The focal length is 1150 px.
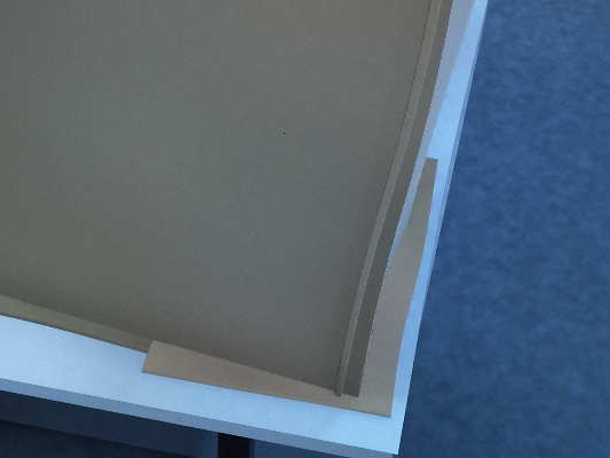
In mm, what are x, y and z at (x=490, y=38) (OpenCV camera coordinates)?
(403, -414, 2494)

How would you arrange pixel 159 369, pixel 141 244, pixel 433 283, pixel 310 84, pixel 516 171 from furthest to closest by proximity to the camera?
pixel 516 171 > pixel 433 283 > pixel 159 369 > pixel 141 244 > pixel 310 84

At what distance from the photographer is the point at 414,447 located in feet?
5.979

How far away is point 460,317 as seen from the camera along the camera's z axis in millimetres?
1995

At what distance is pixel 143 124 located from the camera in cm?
80.3

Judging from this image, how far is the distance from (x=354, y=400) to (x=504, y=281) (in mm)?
1118

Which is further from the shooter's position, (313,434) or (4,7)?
(313,434)

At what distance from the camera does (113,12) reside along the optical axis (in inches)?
28.81

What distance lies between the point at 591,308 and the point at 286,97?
139.9cm

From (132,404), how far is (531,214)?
4.367 feet

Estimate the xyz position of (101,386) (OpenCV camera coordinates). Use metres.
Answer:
(-0.173, 0.134, 0.982)

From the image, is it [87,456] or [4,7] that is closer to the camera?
[4,7]

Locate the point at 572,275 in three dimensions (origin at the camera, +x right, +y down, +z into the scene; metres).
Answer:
(0.484, 0.084, 2.073)

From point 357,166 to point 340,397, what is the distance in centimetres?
28.0

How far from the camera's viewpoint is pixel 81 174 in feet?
2.843

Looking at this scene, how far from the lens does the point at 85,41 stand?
0.760 meters

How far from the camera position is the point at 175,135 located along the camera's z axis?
2.637 feet

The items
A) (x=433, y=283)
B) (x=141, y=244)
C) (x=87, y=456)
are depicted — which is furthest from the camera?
(x=433, y=283)

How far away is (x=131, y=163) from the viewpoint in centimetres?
83.9

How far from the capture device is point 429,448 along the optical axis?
182.3 centimetres

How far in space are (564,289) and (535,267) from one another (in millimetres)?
67

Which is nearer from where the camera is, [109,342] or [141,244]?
[141,244]

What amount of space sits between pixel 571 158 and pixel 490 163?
16.7 cm
